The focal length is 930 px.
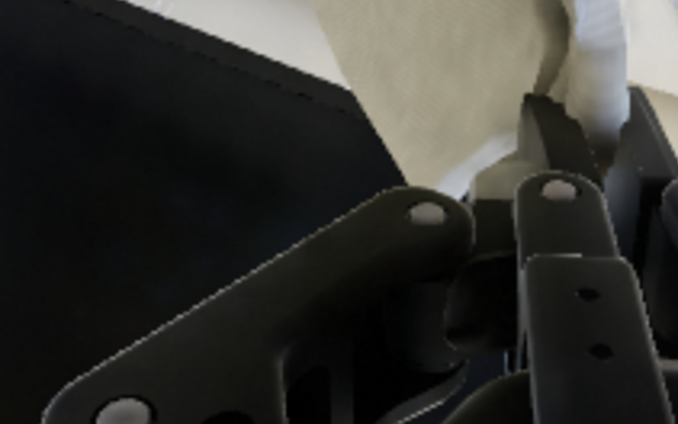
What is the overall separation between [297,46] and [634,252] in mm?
775

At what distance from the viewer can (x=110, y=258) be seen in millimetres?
579

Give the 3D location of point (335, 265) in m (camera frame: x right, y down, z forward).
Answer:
(0.000, 0.006, 0.111)

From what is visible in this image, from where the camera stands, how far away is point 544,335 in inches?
3.60

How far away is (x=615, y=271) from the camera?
99mm

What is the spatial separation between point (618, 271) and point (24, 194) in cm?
53.9

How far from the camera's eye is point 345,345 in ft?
0.358

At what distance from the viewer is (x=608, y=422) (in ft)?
0.265

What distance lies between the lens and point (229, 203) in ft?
1.969

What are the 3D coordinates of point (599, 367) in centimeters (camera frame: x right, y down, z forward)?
(2.4, 1.4, 8.6)

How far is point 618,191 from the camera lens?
149mm

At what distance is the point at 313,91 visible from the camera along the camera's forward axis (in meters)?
0.636

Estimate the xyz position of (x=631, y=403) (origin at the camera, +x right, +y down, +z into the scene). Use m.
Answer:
(0.026, 0.017, 0.082)

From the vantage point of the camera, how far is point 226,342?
99mm

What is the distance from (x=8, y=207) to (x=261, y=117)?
0.551 feet
